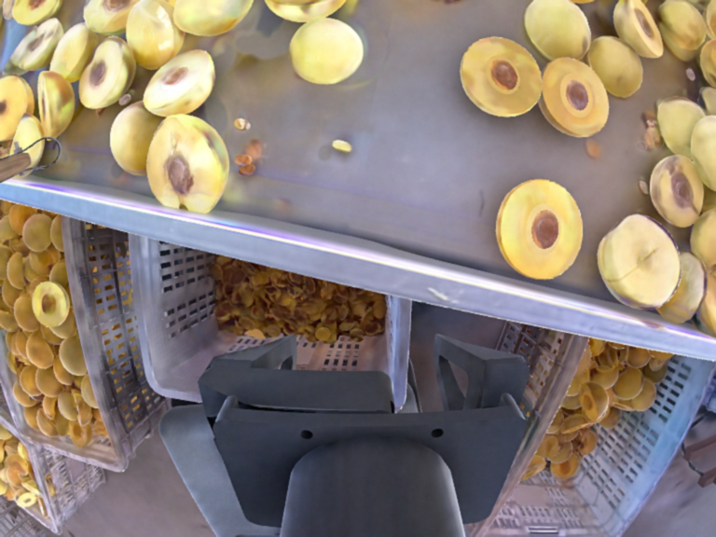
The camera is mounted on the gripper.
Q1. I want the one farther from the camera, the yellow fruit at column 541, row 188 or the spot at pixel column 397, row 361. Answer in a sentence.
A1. Of the yellow fruit at column 541, row 188 and the spot at pixel column 397, row 361, the one with the larger depth is the spot at pixel column 397, row 361.

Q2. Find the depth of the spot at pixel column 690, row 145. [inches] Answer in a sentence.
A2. Looking through the camera, the spot at pixel column 690, row 145 is about 8in away.

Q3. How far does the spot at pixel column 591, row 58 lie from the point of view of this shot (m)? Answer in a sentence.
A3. The spot at pixel column 591, row 58 lies at roughly 0.23m from the camera.

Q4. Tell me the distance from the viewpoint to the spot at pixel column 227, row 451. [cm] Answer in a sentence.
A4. The spot at pixel column 227, row 451 appears at a camera distance of 10cm.

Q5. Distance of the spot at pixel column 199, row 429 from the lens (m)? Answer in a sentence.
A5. The spot at pixel column 199, row 429 is at a depth of 0.53m.

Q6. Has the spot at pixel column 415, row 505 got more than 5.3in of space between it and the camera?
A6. No

